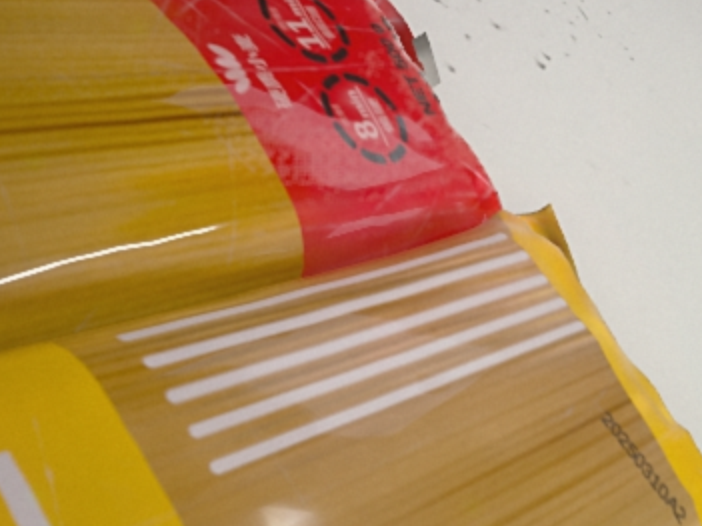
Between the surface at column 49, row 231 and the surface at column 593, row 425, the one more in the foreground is the surface at column 49, row 231.
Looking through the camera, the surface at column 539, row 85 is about 32 centimetres away.
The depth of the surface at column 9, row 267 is 15 centimetres.
